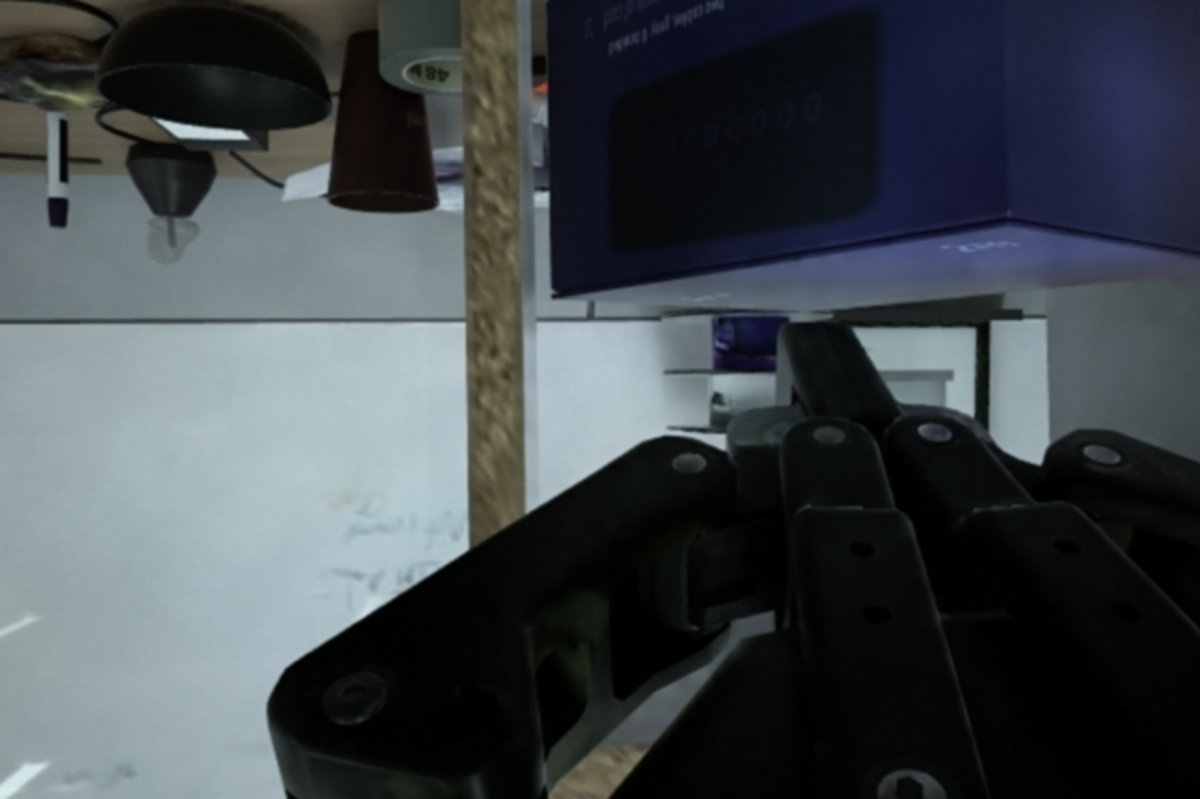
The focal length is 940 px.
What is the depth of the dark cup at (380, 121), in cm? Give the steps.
Real span ~ 7.1 cm
Edge pixels: (337, 117), (428, 127)
Span in the image = sqrt((428 - 337)**2 + (127 - 117)**2) = 92 px
Distance from the camera = focal length * real span / span in the image = 940 * 7.1 / 92 = 72.5 cm
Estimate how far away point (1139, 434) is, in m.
0.449
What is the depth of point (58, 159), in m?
0.929
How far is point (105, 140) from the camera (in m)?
1.069
